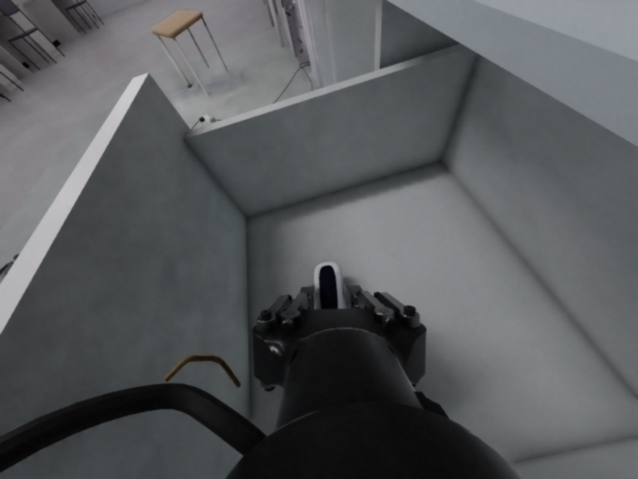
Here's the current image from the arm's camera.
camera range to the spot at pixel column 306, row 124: 239 mm
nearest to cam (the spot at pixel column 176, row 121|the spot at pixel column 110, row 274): The spot at pixel column 110, row 274
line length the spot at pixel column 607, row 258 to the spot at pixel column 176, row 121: 395 mm
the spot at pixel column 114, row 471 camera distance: 96 mm
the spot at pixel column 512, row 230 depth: 234 mm
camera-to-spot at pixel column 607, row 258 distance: 159 mm
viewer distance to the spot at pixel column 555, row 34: 69 mm
